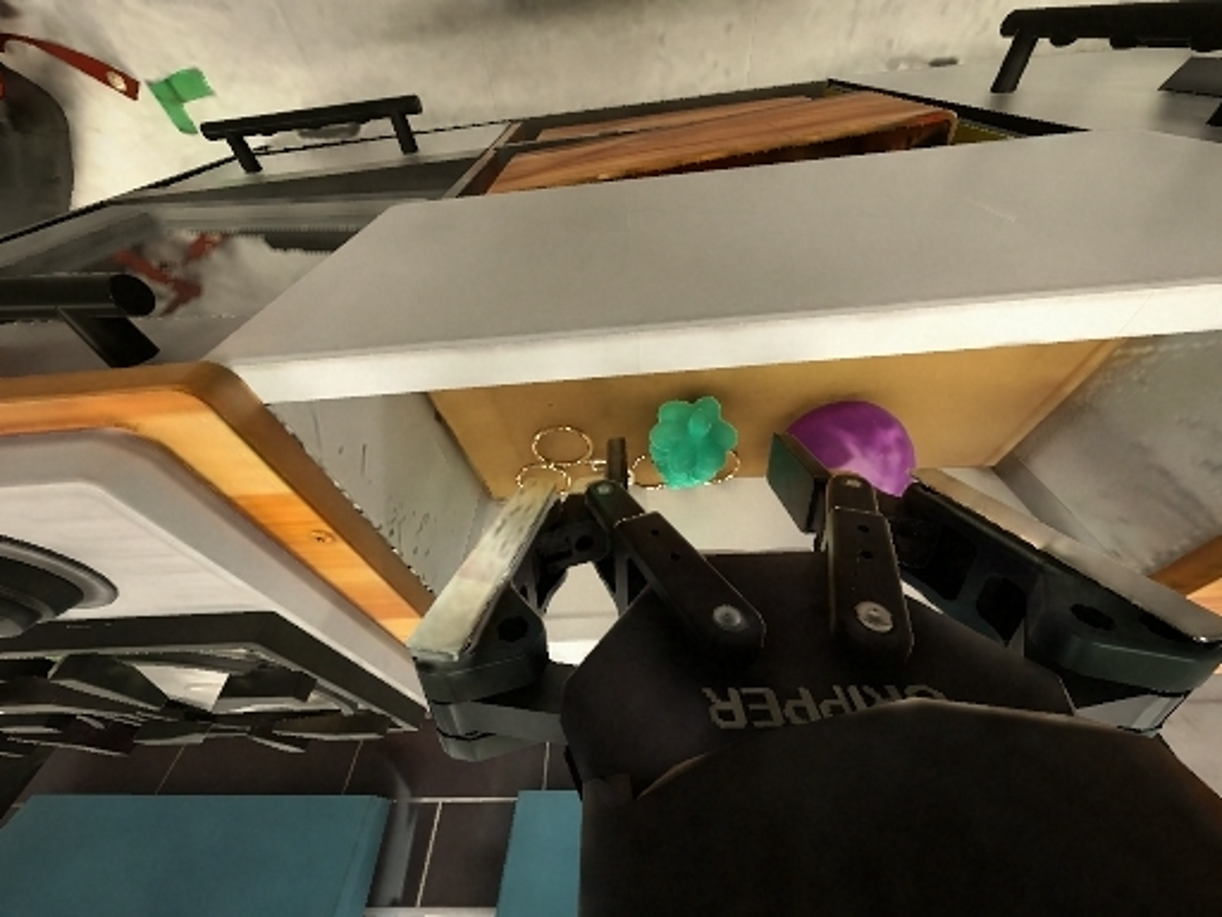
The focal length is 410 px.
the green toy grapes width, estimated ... 0.039 m.
